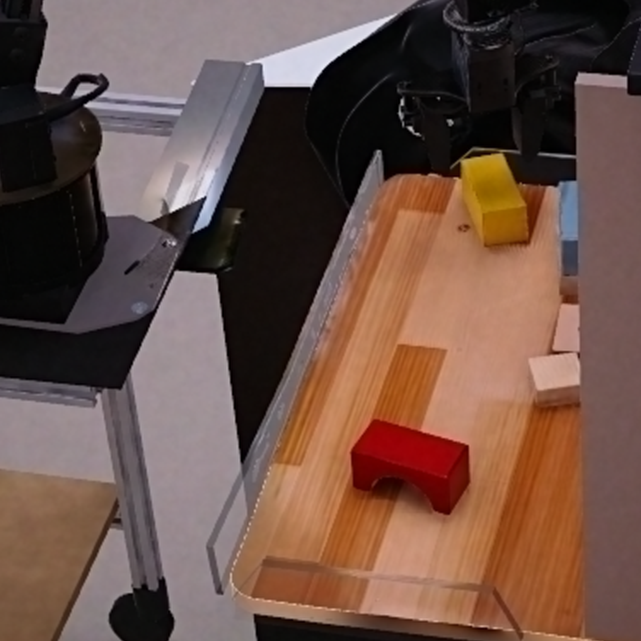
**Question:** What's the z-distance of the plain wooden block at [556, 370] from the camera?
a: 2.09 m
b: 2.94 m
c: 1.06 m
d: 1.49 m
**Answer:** d

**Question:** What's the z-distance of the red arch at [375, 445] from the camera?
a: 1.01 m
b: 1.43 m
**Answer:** b

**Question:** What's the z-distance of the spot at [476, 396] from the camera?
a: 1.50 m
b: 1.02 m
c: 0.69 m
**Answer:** a

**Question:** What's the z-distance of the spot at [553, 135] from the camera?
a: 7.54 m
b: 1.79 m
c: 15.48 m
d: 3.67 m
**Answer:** b

